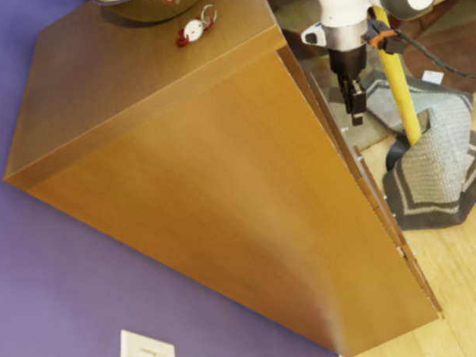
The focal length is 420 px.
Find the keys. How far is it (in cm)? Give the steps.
Pixel: (198, 25)
Edge pixels: (176, 45), (215, 8)
Span in the image = √((215 − 176)² + (45 − 8)²) = 54 px
Actual span ≈ 7.0 cm
Distance from the camera = focal length × actual span / span in the image = 420 × 7.0 / 54 = 54.4 cm
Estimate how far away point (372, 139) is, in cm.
216.5
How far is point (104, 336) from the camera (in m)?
0.597
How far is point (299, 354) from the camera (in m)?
1.244
